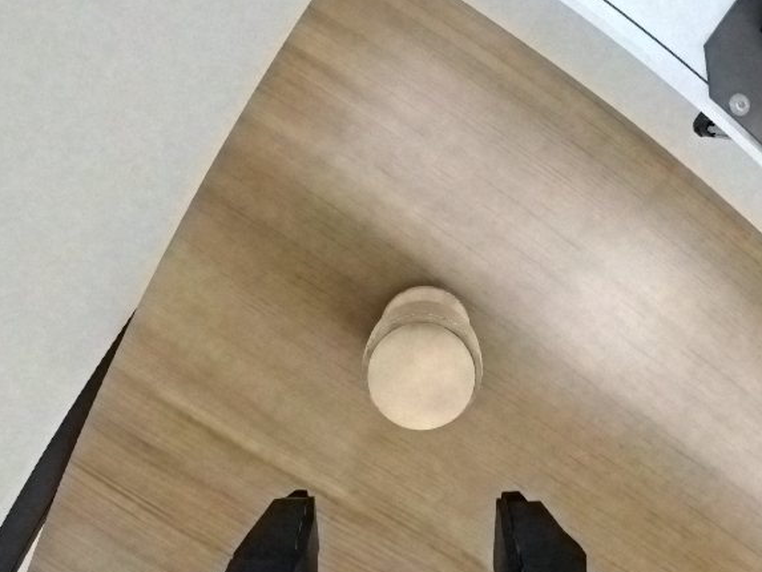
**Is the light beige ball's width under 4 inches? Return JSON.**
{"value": true}

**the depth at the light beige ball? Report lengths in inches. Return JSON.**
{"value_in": 9.5}

